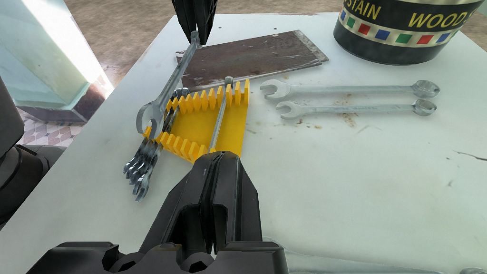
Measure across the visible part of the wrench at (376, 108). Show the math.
Real size ≈ 15.5 cm
Edges: (289, 110), (436, 108)
Size in pixels = √((436 − 289)² + (110 − 108)²) = 147 px
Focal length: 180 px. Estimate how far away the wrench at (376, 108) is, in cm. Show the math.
Depth = focal length × real size / size in pixels = 180 × 15.5 / 147 = 19.0 cm
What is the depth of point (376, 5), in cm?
21.7
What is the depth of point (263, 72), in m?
0.242
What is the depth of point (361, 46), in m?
0.252
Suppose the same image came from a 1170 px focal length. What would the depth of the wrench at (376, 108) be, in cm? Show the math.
Depth = focal length × real size / size in pixels = 1170 × 15.5 / 147 = 123.4 cm
